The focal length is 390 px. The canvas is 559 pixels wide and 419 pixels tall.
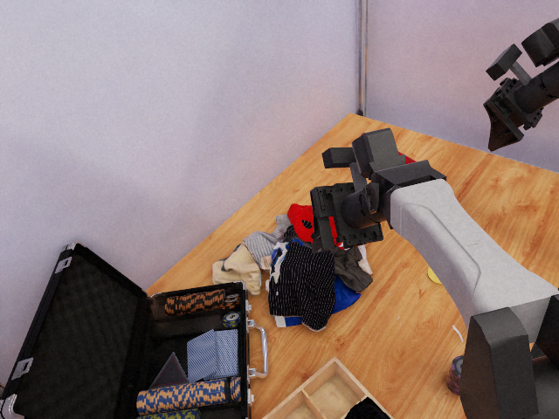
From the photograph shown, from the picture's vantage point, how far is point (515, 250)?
2.751 feet

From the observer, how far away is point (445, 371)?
68.6cm

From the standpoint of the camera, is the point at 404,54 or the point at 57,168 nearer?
the point at 57,168

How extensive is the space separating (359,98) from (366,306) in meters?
0.765

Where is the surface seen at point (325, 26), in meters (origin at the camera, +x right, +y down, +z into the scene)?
(0.122, -0.485, 1.045)

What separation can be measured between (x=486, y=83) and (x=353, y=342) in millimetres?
762

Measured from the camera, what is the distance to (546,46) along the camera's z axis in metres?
0.682

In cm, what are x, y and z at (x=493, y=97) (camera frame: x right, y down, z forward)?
(41.6, -21.8, 76.5)

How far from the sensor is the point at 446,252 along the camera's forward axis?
35.7cm

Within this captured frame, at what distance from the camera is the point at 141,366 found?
0.730 metres

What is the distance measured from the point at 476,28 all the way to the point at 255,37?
0.548 m

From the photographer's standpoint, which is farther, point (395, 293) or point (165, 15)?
point (395, 293)

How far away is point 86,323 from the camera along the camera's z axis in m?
0.687

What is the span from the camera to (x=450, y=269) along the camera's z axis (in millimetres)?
355

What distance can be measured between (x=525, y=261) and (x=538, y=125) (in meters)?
0.407

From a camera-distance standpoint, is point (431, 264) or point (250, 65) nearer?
point (431, 264)

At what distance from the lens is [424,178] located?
0.454m
